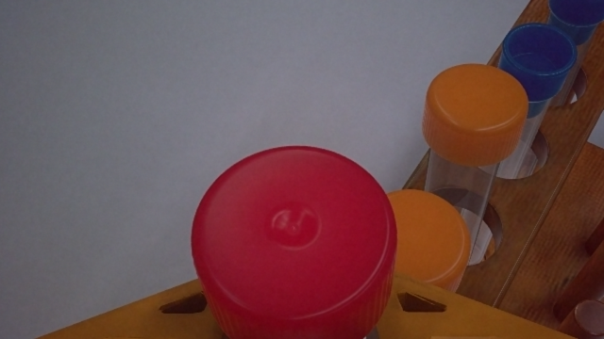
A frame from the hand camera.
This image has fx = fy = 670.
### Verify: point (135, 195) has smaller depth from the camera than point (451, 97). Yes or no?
No.

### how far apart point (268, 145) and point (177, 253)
62 mm.

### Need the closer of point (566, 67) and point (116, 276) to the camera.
Point (566, 67).

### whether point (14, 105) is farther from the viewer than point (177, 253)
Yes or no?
Yes.

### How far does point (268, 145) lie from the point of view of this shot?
290 mm.

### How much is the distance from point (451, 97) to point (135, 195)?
175 mm.

